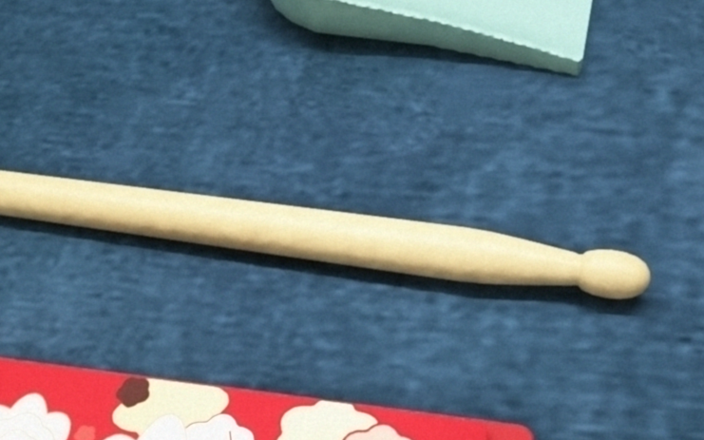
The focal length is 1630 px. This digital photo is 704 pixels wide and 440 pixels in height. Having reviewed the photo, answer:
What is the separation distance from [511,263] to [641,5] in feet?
0.454

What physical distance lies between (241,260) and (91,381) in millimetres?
66

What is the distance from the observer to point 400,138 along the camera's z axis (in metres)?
0.549

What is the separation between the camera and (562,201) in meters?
0.528

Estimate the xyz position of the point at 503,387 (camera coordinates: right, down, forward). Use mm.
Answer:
(45, 50, 484)

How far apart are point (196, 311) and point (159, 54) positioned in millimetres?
115

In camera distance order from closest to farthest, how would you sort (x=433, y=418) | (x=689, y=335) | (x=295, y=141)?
1. (x=433, y=418)
2. (x=689, y=335)
3. (x=295, y=141)

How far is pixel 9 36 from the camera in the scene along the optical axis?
58.8cm

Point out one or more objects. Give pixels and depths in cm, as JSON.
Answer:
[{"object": "wooden stick", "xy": [489, 254], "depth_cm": 49.6}]

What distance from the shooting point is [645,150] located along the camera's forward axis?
1.773 ft

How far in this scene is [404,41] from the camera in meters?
0.576

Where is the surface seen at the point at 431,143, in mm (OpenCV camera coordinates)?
(27, -26, 547)

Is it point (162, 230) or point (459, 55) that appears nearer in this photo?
point (162, 230)

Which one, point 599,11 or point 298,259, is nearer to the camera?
point 298,259

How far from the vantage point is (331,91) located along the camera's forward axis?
1.849 ft

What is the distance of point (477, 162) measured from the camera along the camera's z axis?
0.540 meters

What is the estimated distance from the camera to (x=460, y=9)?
58.3cm

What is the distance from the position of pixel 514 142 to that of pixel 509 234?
0.040 metres
